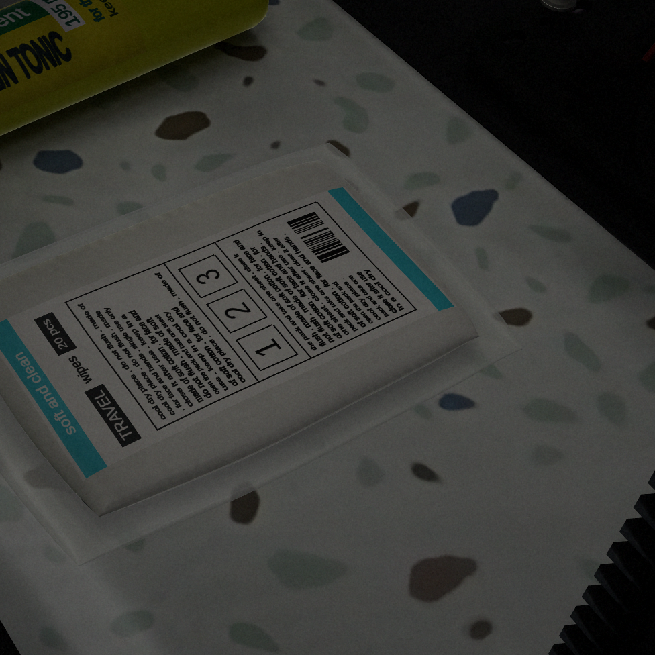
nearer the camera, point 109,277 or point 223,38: Point 109,277
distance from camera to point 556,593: 0.369 m
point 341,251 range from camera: 0.427 m
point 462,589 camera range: 0.366 m
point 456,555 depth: 0.373 m
